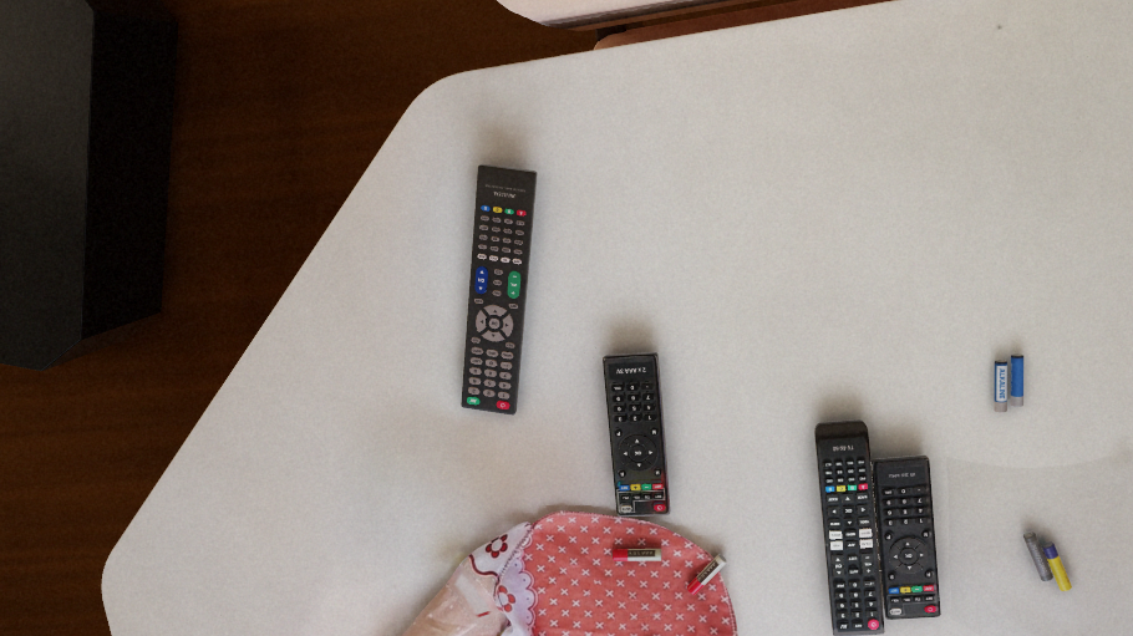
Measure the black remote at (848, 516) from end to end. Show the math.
Actual size ≈ 19.1 cm
Endpoints: (840, 420), (859, 635)
Apparent size = √((859 - 840)² + (635 - 420)²) = 216 px
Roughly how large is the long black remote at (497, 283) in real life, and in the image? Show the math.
Actual size ≈ 21.5 cm
Endpoints: (487, 411), (507, 166)
Apparent size = √((507 - 487)² + (411 - 166)²) = 246 px
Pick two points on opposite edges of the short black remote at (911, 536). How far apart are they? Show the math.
Actual size ≈ 4.7 cm
Endpoints: (877, 539), (934, 535)
Apparent size = √((934 - 877)² + (539 - 535)²) = 57 px
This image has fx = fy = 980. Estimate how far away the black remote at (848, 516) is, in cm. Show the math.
Depth = focal length · actual size / apparent size = 980 · 19.1 / 216 = 86.7 cm
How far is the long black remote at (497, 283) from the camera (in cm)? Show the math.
Depth = focal length · actual size / apparent size = 980 · 21.5 / 246 = 85.7 cm
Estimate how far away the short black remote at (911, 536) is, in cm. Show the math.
Depth = focal length · actual size / apparent size = 980 · 4.7 / 57 = 80.8 cm
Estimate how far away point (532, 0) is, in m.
0.685
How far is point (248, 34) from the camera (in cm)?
160.9
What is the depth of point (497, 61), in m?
1.575
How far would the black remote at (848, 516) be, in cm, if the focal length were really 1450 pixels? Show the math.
Depth = focal length · actual size / apparent size = 1450 · 19.1 / 216 = 128.2 cm
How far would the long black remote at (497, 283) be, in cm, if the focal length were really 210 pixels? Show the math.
Depth = focal length · actual size / apparent size = 210 · 21.5 / 246 = 18.4 cm
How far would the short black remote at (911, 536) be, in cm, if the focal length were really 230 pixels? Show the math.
Depth = focal length · actual size / apparent size = 230 · 4.7 / 57 = 19.0 cm
